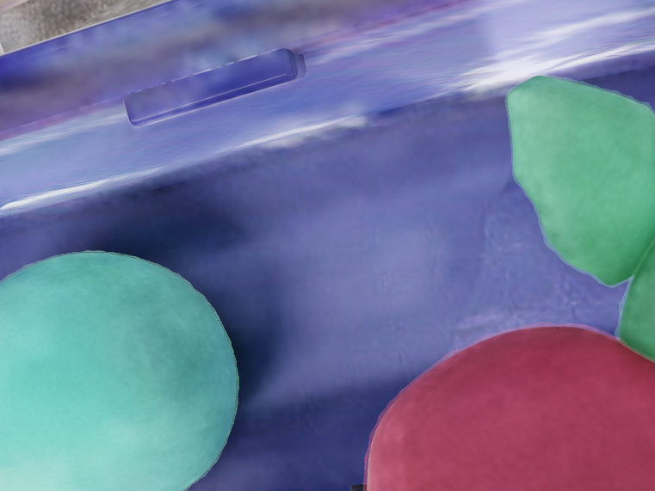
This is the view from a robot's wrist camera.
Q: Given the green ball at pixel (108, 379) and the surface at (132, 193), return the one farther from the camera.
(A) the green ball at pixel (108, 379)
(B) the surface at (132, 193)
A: (B) the surface at (132, 193)
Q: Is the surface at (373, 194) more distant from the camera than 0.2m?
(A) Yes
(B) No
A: (A) Yes
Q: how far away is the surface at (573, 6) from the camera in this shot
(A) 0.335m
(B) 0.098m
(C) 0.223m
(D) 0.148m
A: (D) 0.148m
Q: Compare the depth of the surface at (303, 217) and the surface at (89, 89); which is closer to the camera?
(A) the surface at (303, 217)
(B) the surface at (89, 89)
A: (B) the surface at (89, 89)
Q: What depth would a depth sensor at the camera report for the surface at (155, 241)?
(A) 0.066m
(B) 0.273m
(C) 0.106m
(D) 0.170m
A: (B) 0.273m
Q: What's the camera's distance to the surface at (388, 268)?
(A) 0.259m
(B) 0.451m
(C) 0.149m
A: (A) 0.259m
